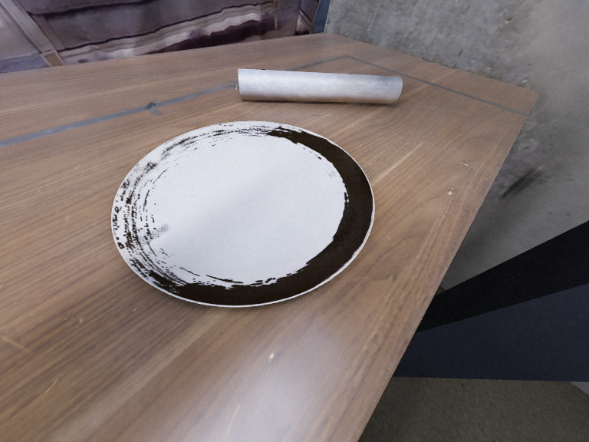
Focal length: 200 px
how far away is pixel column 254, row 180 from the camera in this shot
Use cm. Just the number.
23.6
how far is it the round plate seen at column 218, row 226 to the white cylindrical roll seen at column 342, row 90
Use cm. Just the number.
34.3
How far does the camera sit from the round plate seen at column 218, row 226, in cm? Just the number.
19.3
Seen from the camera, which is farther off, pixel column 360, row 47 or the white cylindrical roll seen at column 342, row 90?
pixel column 360, row 47
